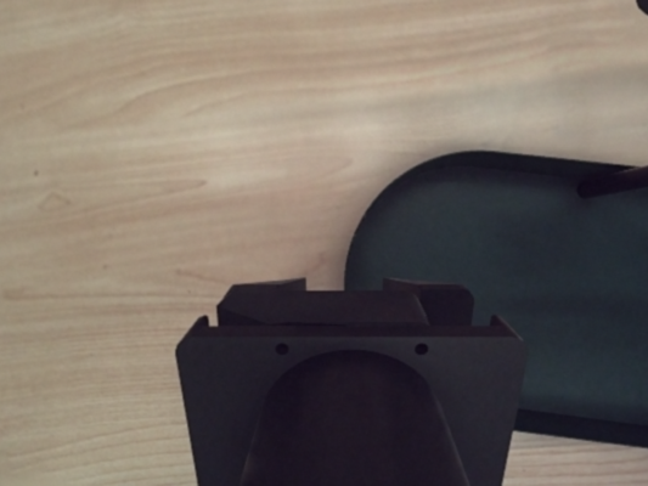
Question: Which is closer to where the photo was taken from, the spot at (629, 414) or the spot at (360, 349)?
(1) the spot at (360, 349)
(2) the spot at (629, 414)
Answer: 1

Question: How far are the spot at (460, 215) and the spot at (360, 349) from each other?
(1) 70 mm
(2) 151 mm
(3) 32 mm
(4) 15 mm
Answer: 2

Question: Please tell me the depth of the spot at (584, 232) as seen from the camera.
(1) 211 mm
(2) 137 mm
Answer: 1

